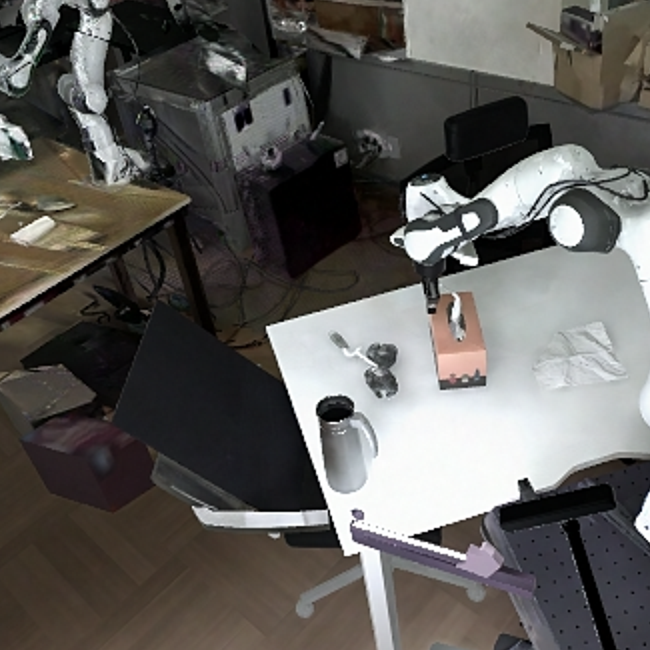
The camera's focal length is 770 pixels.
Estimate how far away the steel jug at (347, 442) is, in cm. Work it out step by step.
Actual size ~ 11.7 cm
Endpoints: (322, 446), (375, 439)
Apparent size = sqrt((375 - 322)**2 + (446 - 439)**2) = 53 px
Depth = focal length * actual size / apparent size = 770 * 11.7 / 53 = 170.0 cm
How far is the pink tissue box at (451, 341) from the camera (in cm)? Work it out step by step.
Actual size ~ 12.9 cm
Endpoints: (432, 344), (481, 337)
Apparent size = sqrt((481 - 432)**2 + (344 - 337)**2) = 49 px
Depth = focal length * actual size / apparent size = 770 * 12.9 / 49 = 202.7 cm
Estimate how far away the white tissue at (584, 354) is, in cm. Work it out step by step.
Actual size ~ 21.0 cm
Endpoints: (532, 366), (613, 349)
Apparent size = sqrt((613 - 532)**2 + (366 - 349)**2) = 83 px
Depth = focal length * actual size / apparent size = 770 * 21.0 / 83 = 194.8 cm
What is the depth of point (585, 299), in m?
2.111
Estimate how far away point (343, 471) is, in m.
1.674
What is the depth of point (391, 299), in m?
2.237
